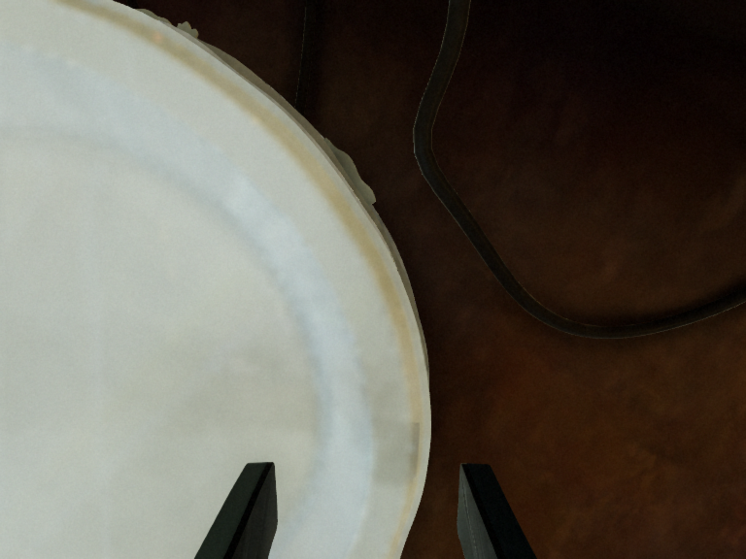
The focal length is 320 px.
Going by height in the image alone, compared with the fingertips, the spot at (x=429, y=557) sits lower.
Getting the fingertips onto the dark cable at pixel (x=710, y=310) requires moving 12 cm right, 4 cm up and 3 cm forward.
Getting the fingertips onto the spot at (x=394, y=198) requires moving 1 cm right, 8 cm up and 7 cm forward.
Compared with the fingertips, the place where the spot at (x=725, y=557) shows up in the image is lower.
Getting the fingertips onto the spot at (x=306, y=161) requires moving 2 cm left, 9 cm up and 1 cm forward.
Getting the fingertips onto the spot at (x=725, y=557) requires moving 13 cm right, 5 cm down and 2 cm forward.
